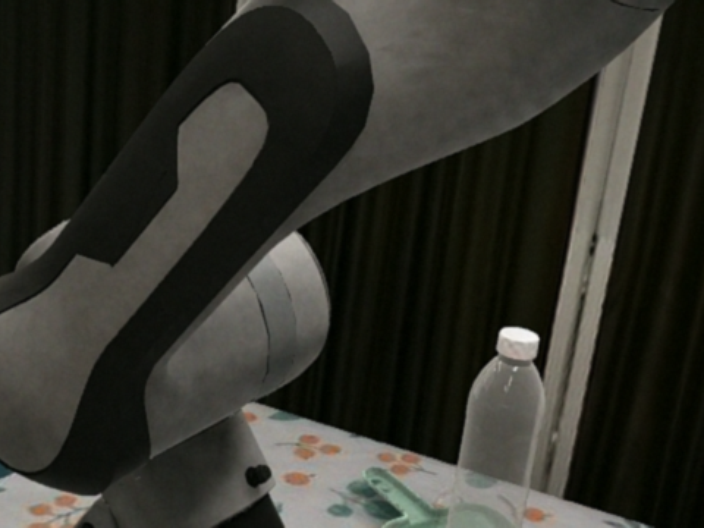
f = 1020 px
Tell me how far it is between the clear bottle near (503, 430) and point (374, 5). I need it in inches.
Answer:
Around 19.2 inches.
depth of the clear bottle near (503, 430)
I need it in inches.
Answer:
Around 29.5 inches.
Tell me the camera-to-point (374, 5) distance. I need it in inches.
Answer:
Around 12.5 inches.
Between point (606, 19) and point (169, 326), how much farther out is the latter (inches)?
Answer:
Around 2.0 inches.
